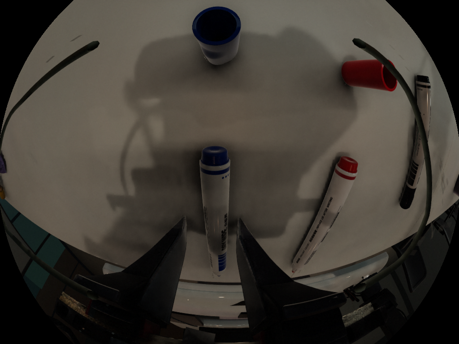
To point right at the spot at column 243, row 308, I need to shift 4.1 centimeters to the right and 27.8 centimeters down.
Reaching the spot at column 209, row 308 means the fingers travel 2.9 centimeters to the left, 27.4 centimeters down and 0.6 centimeters forward.
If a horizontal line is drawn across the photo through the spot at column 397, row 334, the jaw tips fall above it.
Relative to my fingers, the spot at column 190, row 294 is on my left.
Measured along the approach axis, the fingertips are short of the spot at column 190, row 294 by 1.5 centimeters.
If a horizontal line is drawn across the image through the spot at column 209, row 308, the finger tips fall above it.
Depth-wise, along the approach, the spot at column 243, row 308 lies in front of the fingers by 0.5 centimeters.
